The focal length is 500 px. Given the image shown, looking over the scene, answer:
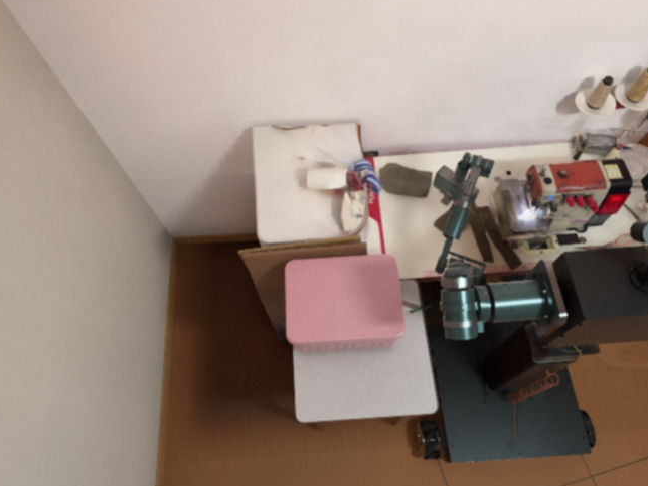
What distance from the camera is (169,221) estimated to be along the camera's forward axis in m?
2.514

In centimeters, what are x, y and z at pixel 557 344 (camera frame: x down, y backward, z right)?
(25.9, -129.7, 59.7)

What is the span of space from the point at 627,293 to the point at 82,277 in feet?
5.163

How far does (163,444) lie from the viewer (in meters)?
2.266

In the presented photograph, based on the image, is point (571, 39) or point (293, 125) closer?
point (571, 39)

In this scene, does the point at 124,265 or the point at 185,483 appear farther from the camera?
the point at 185,483

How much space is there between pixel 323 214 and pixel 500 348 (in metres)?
0.856

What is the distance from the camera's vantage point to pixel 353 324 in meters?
1.501

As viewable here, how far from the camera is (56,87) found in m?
1.583

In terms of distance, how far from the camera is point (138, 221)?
7.225 ft

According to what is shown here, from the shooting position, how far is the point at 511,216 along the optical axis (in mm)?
1761

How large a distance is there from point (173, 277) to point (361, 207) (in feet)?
4.435

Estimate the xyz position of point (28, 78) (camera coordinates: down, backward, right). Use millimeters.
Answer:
(-481, -1427, -866)

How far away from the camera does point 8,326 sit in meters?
1.254

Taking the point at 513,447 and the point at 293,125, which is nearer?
the point at 293,125

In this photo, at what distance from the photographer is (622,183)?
5.402 feet

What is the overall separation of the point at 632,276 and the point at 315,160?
3.407 ft

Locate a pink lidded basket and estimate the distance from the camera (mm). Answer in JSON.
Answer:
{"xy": [332, 294], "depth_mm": 1544}

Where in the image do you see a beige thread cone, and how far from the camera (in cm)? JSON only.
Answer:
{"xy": [606, 87], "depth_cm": 161.4}
